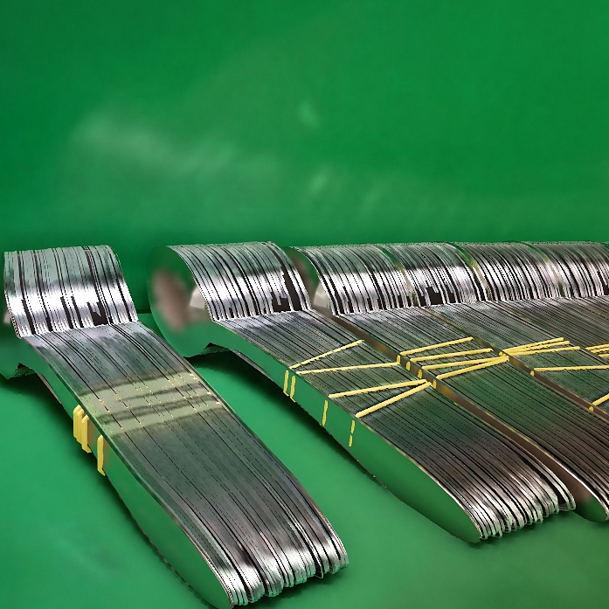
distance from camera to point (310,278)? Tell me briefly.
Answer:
273 millimeters, roughly.
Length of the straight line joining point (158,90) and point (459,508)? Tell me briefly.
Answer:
Estimated: 207 millimeters.
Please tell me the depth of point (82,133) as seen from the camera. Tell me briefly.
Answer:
Roughly 272 millimeters.
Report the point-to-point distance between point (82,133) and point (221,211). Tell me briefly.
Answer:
Around 70 millimeters, point to point.
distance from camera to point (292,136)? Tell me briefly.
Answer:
312 millimeters from the camera.
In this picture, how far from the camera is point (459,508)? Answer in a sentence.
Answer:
The camera is 177 millimeters from point (459,508).
